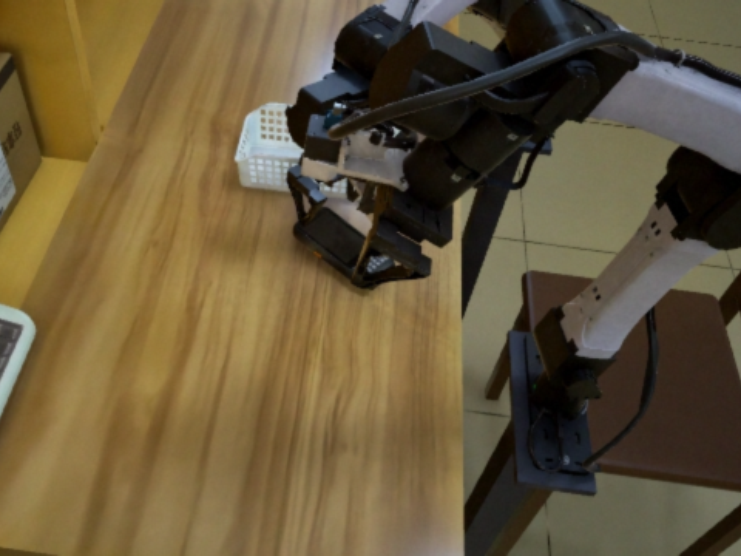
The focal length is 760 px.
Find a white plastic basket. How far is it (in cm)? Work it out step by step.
Position in the image: (269, 176)
Opposite edges: (260, 188), (282, 103)
Span in the image = √((282 − 260)² + (188 − 103)²) = 88 px
Real span ≈ 14.0 cm
Distance = focal length × real span ÷ span in the image = 760 × 14.0 ÷ 88 = 120.9 cm
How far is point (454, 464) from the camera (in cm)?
90.9
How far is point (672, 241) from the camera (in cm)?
70.8
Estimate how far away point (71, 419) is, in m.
0.913
